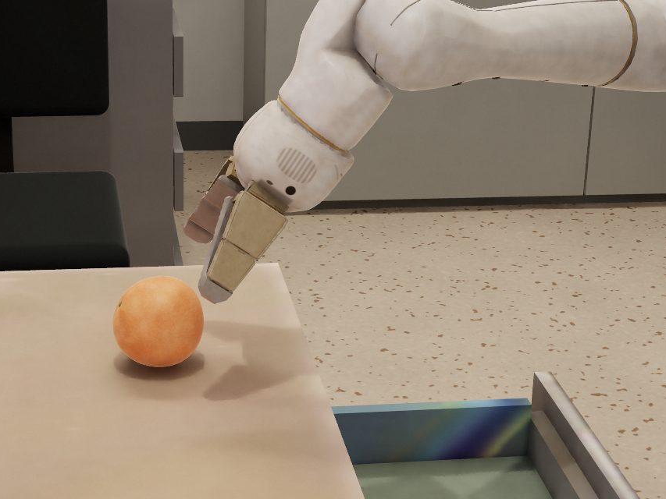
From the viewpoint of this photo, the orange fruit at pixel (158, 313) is 1.31 m away.
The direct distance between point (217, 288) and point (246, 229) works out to 0.05 m.
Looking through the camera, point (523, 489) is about 1.59 m away.
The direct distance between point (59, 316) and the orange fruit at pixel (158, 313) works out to 0.18 m.
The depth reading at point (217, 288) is 1.26 m.
